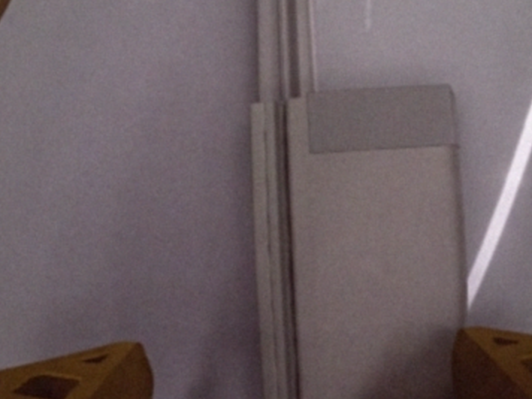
Compared with the jaws, the spot at pixel [522, 81] is off to the right.
For the fingertips to be even with the spot at pixel [522, 81], the arm must advance 3.8 cm.
Aligning the fingers with the spot at pixel [522, 81], as seen in the wrist camera, takes a vertical move of 5.4 cm up.
